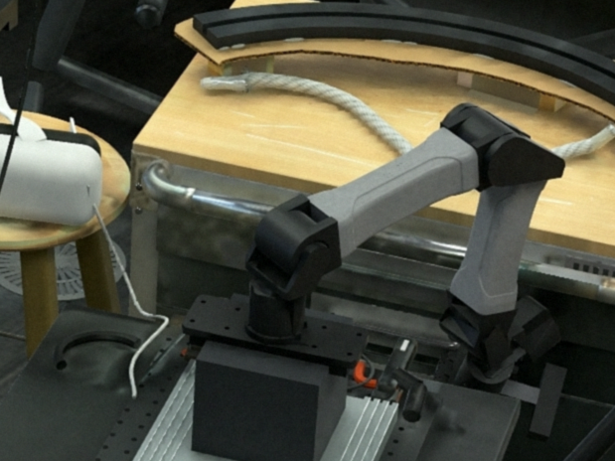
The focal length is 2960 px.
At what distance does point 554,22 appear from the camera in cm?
517.2

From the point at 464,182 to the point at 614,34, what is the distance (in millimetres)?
1442

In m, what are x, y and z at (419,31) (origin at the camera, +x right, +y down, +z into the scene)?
(0.144, -0.255, 3.793)

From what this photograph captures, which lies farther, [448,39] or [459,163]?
[448,39]

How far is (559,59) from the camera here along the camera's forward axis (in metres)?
3.757

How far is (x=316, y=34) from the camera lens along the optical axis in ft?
12.427

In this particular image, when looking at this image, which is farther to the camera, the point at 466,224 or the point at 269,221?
the point at 466,224

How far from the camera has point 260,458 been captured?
3.266 metres

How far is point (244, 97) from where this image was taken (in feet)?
12.346

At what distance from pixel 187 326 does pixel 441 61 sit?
2.235 ft

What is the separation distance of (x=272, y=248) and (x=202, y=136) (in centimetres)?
50.6

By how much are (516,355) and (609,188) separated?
0.268m

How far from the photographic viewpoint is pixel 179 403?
132.27 inches

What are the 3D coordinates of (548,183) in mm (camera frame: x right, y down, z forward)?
(296, -58, 3632)

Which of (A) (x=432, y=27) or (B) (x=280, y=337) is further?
(A) (x=432, y=27)

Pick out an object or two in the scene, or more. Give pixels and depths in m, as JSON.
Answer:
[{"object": "white rope", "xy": [314, 89], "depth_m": 3.764}]

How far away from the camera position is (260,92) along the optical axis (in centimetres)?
377.6

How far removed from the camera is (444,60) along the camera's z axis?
3.772 meters
